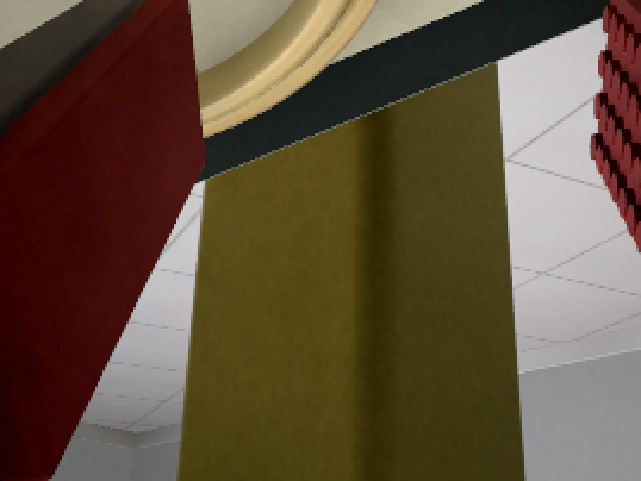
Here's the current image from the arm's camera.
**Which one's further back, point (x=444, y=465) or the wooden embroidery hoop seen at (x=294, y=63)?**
point (x=444, y=465)

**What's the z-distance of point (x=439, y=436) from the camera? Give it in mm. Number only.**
431

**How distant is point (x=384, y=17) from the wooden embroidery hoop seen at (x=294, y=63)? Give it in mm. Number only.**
18

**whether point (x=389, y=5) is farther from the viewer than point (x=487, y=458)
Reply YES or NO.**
NO

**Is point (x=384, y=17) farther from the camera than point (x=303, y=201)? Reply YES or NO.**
NO

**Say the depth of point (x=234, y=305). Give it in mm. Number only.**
488

